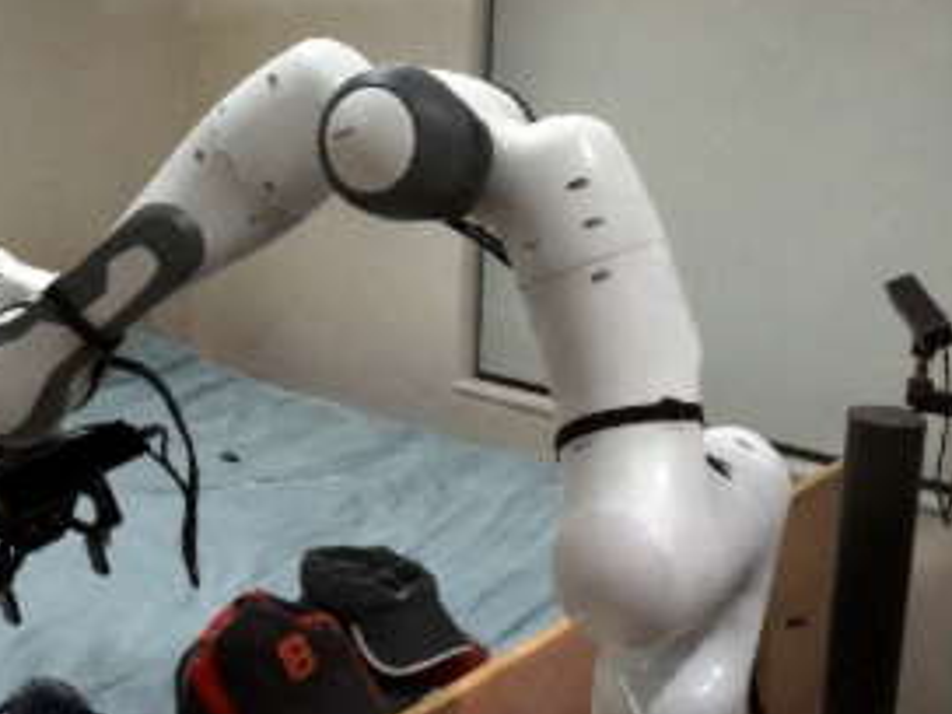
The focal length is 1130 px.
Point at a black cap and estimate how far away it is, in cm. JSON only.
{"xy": [386, 600], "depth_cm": 133.7}
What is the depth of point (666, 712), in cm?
77.2
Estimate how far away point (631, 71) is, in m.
2.537
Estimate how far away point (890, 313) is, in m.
2.261
